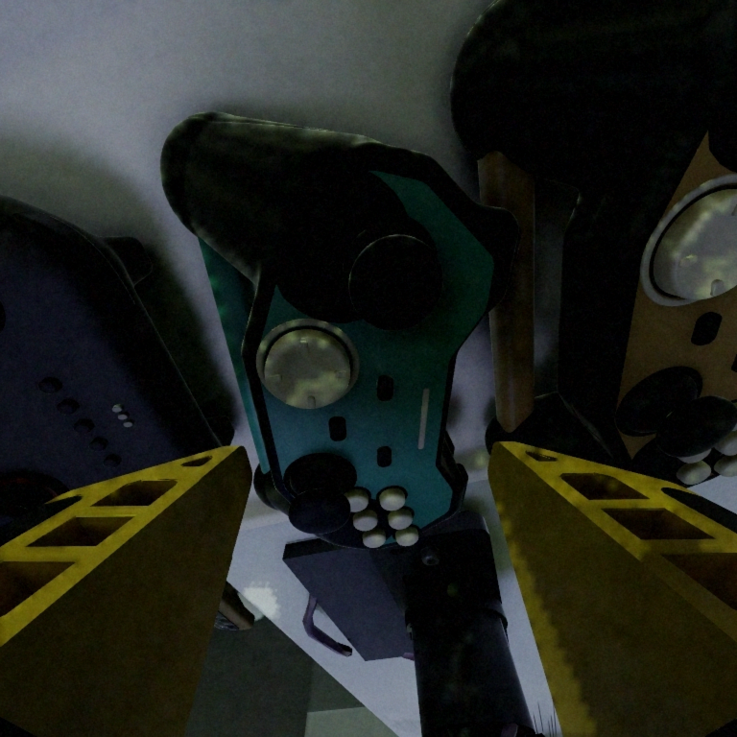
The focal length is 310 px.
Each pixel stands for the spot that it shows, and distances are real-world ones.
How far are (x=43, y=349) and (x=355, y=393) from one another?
8.3 cm

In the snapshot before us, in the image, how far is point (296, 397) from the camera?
0.080 metres

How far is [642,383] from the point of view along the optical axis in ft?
0.275

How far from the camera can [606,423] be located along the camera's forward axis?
9.0cm

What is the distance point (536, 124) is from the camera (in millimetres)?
70

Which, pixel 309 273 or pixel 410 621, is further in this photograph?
pixel 410 621

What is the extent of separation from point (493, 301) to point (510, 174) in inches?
1.38

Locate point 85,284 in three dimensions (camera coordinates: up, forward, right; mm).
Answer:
(21, 80, -72)

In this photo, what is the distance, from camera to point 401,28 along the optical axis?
8.3 cm

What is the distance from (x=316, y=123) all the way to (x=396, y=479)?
0.114m

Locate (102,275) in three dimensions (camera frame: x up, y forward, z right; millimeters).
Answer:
(25, 84, -71)

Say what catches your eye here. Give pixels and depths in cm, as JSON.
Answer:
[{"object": "teal black game controller", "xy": [352, 292], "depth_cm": 5.9}]

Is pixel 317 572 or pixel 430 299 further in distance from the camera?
pixel 317 572

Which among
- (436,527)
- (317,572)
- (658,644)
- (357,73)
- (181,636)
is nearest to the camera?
(658,644)

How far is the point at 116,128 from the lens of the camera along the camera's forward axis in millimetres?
93

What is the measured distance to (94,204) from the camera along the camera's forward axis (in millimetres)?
104

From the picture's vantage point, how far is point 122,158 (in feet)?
0.319

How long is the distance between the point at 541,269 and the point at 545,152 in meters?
0.049
